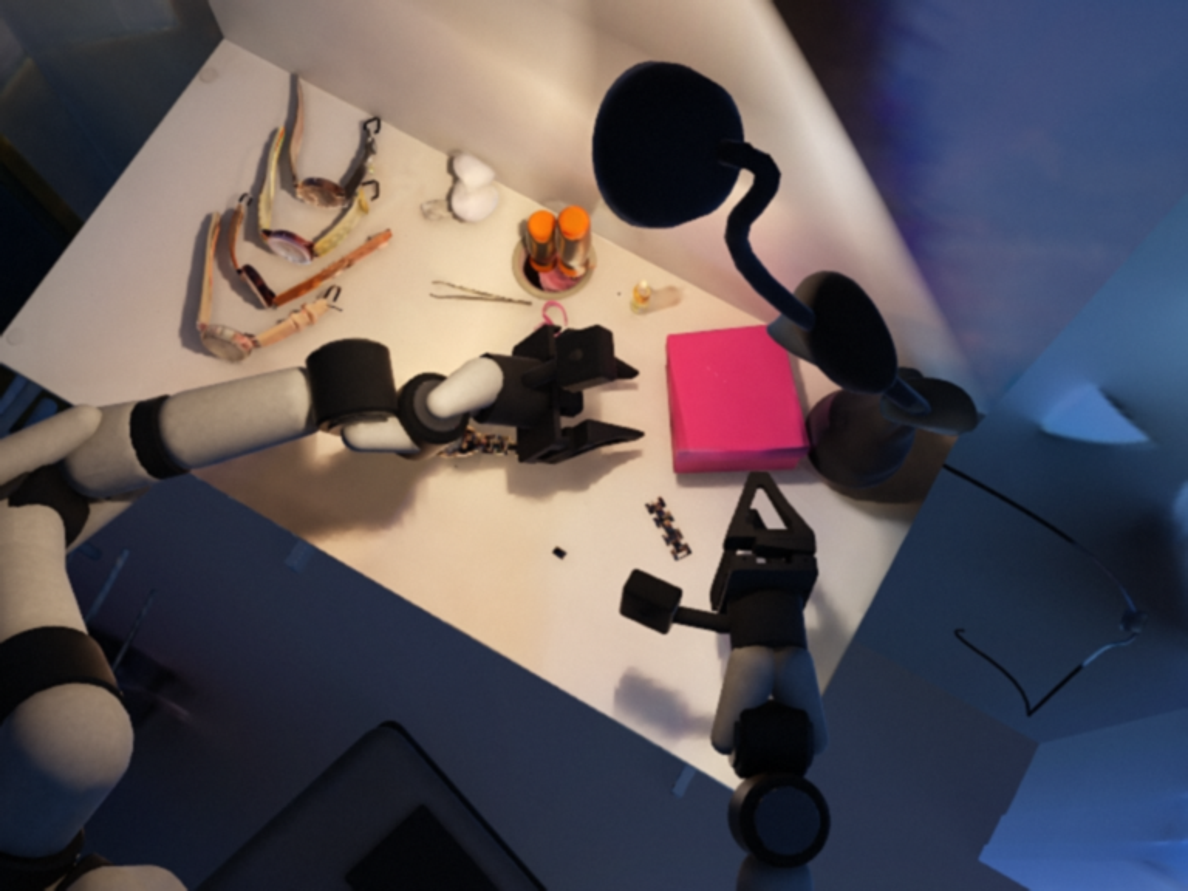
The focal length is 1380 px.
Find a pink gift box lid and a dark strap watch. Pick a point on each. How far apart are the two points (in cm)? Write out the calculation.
Pink gift box lid: pixel (735, 407), depth ≈ 113.8 cm
Dark strap watch: pixel (307, 191), depth ≈ 124.3 cm
Gap in the image plane ≈ 42.3 cm
Depth gap = 124.3 − 113.8 = 10.5 cm
Straight-line distance = √(gap in the image plane² + depth gap²) = √(42.3² + 10.5²) = 43.6 cm
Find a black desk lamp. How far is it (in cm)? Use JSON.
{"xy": [667, 129], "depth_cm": 71.0}
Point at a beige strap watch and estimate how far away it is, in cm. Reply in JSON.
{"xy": [231, 347], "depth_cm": 119.6}
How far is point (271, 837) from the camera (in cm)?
197.7
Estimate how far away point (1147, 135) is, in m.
0.746
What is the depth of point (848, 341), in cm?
89.8
